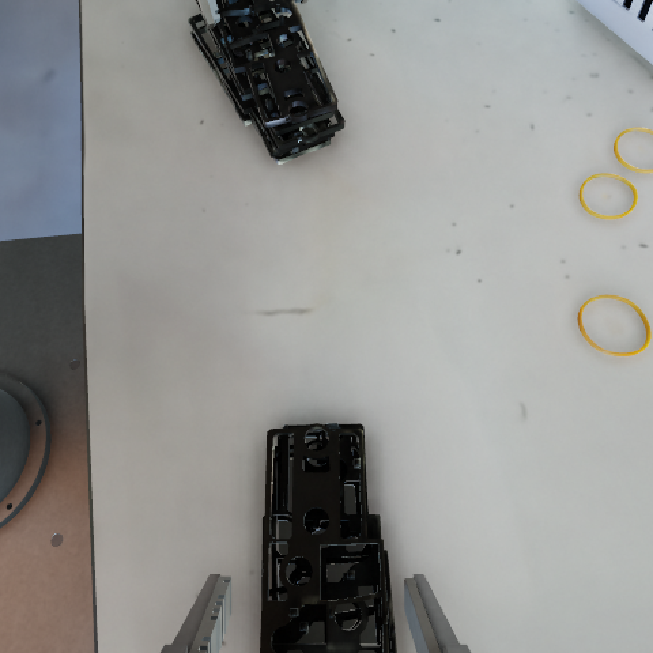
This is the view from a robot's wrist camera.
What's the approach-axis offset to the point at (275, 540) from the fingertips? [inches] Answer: It's 1 in.
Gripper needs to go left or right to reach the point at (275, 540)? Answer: Confirmed: left.
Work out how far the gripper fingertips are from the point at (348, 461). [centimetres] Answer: It's 5 cm.
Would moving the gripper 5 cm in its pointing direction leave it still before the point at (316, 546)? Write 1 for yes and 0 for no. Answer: 0
